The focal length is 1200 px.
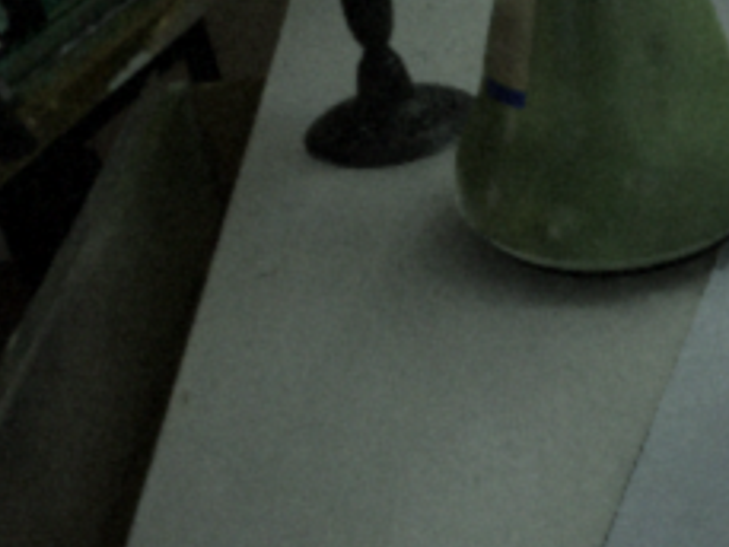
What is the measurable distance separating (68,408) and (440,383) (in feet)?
1.194

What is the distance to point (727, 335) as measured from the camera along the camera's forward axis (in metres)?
0.425

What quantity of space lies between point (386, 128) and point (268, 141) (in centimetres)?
7.6

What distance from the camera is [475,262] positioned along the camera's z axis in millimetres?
502

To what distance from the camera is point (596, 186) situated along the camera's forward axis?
0.449 meters

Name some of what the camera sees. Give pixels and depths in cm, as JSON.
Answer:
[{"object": "green lamp", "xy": [577, 71], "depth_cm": 44.3}]

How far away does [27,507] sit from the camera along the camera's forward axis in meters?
0.668

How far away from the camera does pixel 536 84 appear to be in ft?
1.488

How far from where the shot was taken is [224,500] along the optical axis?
16.07 inches

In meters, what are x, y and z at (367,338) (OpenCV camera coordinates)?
(0.001, 0.025, 0.471)

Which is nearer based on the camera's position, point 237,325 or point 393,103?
point 237,325

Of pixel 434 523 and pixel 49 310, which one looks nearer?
pixel 434 523

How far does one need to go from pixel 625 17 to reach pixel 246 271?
201 mm

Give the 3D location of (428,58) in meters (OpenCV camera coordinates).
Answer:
(0.038, -0.127, 0.701)

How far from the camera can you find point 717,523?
353mm

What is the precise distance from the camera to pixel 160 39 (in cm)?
105.6

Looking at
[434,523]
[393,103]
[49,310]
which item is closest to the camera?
[434,523]

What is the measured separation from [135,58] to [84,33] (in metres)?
0.051
